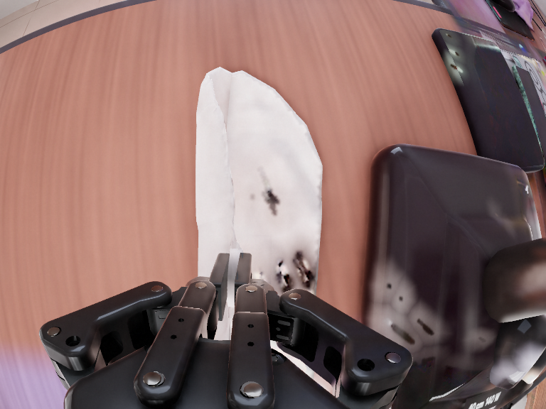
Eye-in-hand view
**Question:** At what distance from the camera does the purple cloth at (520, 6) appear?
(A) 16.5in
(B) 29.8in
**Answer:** A

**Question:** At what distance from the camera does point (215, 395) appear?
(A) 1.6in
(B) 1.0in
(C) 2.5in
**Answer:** C

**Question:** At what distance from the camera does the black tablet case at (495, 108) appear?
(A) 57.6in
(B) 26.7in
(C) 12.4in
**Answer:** C

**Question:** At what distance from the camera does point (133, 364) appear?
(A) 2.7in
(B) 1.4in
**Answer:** A

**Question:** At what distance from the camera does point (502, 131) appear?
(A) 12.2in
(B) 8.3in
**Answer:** A

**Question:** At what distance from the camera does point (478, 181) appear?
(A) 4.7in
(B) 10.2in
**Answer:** B

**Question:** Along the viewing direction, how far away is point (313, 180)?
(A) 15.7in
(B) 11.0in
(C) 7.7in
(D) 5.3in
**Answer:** B

